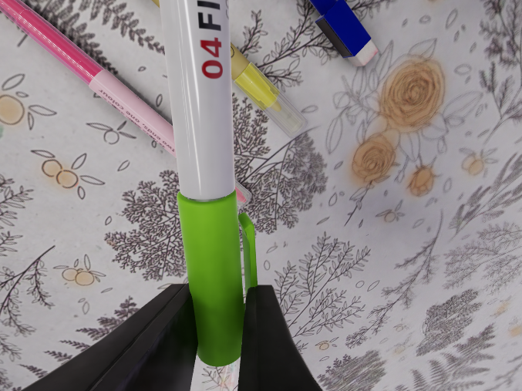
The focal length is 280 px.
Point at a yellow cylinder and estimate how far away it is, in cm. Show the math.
Position in the image: (294, 124)
Opposite edges: (242, 72), (302, 131)
Span in pixels = √((302 − 242)² + (131 − 72)²) = 84 px
Actual span ≈ 3.9 cm
Distance from the camera = focal length × actual span / span in pixels = 280 × 3.9 / 84 = 13.0 cm
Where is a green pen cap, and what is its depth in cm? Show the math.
Position in the image: (216, 301)
Opposite edges: (188, 280), (256, 271)
Span in pixels = √((256 − 188)² + (280 − 271)²) = 69 px
Actual span ≈ 1.4 cm
Distance from the camera = focal length × actual span / span in pixels = 280 × 1.4 / 69 = 5.7 cm
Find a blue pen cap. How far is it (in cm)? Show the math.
Position in the image: (338, 27)
Opposite edges: (325, 35), (354, 14)
Span in pixels = √((354 − 325)² + (35 − 14)²) = 36 px
Actual span ≈ 1.6 cm
Distance from the camera = focal length × actual span / span in pixels = 280 × 1.6 / 36 = 12.4 cm
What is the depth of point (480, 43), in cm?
15.2
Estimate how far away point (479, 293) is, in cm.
23.1
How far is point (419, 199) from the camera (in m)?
0.184
